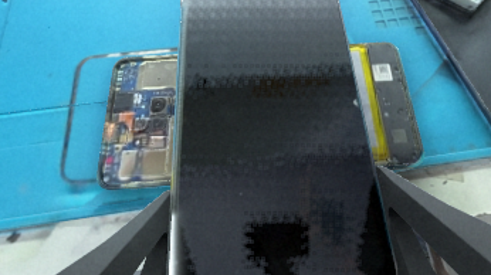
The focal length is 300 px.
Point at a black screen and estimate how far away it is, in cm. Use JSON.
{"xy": [278, 143], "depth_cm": 11.3}
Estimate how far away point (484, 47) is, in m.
0.183
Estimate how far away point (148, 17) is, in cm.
19.4
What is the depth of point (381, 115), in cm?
15.9
